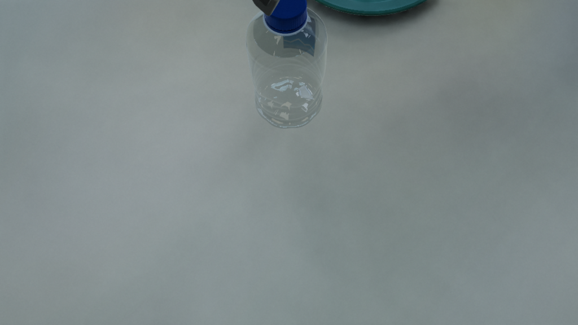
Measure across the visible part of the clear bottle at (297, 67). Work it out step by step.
True size ≈ 5.8 cm
Edges: (250, 71), (325, 66)
Size in the image = √((325 - 250)² + (71 - 66)²) = 75 px
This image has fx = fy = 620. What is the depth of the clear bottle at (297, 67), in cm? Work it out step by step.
Depth = focal length · true size / size in the image = 620 · 5.8 / 75 = 47.9 cm
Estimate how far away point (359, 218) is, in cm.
49.5
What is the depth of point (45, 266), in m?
0.484
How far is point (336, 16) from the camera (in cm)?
57.9
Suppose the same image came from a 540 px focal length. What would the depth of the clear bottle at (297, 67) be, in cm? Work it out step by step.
Depth = focal length · true size / size in the image = 540 · 5.8 / 75 = 41.8 cm
